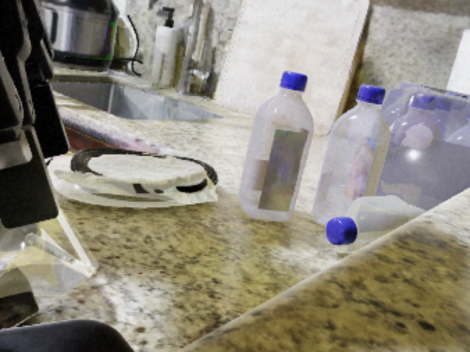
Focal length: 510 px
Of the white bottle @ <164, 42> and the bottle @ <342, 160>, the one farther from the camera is the white bottle.
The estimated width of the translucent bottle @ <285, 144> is 7.3 centimetres.
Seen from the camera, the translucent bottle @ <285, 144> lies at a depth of 59.8 centimetres.
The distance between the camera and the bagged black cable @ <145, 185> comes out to 58.5 centimetres.
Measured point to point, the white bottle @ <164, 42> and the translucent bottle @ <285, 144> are 104.6 centimetres apart.
